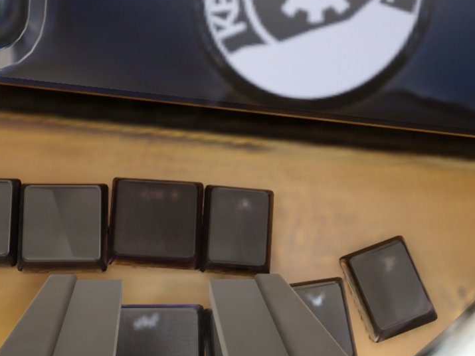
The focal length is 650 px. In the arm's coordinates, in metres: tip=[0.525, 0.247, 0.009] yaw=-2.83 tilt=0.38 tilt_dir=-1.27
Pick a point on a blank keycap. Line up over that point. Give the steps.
Blank keycap: at (68, 214)
Where the gripper would land: (163, 338)
Error right in the image ≈ -0.019 m
Error up in the image ≈ 0.024 m
Image right, in the arm's axes = (cos(yaw), sin(yaw)) = (cos(-2.83), sin(-2.83)) = (-0.952, -0.307)
Image up, in the arm's axes = (-sin(yaw), cos(yaw)) = (0.307, -0.952)
Move = error right × image right + error up × image up = -0.019 × (-0.952, -0.307) + 0.024 × (0.307, -0.952) = (0.025, -0.017) m
Goal = tip + move = (0.525, 0.247) + (0.025, -0.017) = (0.550, 0.230) m
Length of the move = √(0.025² + (-0.017)²) = 0.030 m
Lined up before the move (within 0.02 m)? 0.030 ≥ 0.02, so no
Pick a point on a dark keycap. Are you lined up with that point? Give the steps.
Dark keycap: at (390, 305)
Where the gripper would land: (163, 338)
Error right in the image ≈ 0.045 m
Error up in the image ≈ 0.006 m
Image right, in the arm's axes = (cos(yaw), sin(yaw)) = (cos(-2.83), sin(-2.83)) = (-0.952, -0.307)
Image up, in the arm's axes = (-sin(yaw), cos(yaw)) = (0.307, -0.952)
Move = error right × image right + error up × image up = 0.045 × (-0.952, -0.307) + 0.006 × (0.307, -0.952) = (-0.041, -0.020) m
Goal = tip + move = (0.525, 0.247) + (-0.041, -0.020) = (0.484, 0.227) m
Length of the move = √((-0.041)² + (-0.020)²) = 0.046 m
Lined up (within 0.02 m)? 0.046 ≥ 0.02, so no
